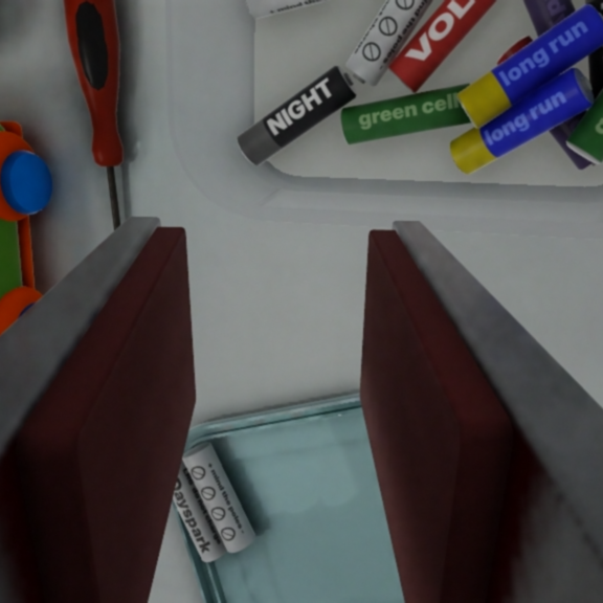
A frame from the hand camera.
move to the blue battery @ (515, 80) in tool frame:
Right by 7.7 cm, up by 2.0 cm, forward by 13.5 cm.
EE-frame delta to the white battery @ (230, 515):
Left by 2.9 cm, down by 16.3 cm, forward by 14.9 cm.
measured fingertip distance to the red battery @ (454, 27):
17.5 cm.
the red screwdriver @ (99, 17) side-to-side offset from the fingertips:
Left by 7.0 cm.
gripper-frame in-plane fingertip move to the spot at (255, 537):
Left by 2.0 cm, down by 18.2 cm.
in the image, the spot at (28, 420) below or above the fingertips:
Below.
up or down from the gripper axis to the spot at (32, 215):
Down.
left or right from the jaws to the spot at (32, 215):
Left.
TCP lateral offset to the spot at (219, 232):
Left by 2.8 cm.
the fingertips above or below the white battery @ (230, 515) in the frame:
Above.
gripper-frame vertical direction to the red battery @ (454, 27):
Up.
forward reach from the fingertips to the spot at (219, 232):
19.1 cm.
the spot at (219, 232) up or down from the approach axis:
Down.
